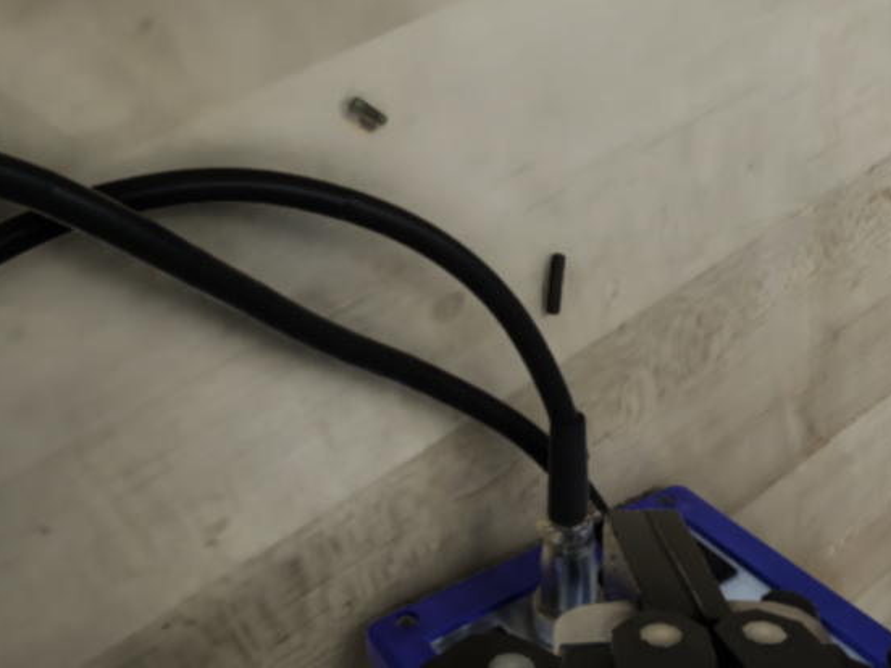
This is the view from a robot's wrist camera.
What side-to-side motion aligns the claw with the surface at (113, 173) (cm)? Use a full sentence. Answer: I need to move sideways to line up with the surface at (113, 173), and the move is 9cm left.
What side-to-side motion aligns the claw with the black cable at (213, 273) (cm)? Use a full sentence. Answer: I need to move sideways to line up with the black cable at (213, 273), and the move is 7cm left.
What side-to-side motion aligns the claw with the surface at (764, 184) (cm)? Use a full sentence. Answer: I need to move sideways to line up with the surface at (764, 184), and the move is 5cm right.
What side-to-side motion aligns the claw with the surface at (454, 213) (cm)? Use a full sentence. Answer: I need to move sideways to line up with the surface at (454, 213), and the move is 3cm left.
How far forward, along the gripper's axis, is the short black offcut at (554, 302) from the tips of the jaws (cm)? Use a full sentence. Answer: In the gripper's forward direction, the gap from the tips to the short black offcut at (554, 302) measures 7cm.
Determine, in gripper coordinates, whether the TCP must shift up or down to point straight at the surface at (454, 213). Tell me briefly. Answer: Move the gripper up.
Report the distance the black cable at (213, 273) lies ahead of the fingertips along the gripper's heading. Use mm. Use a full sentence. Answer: Measured along the approach axis, the fingertips are short of the black cable at (213, 273) by 8mm.
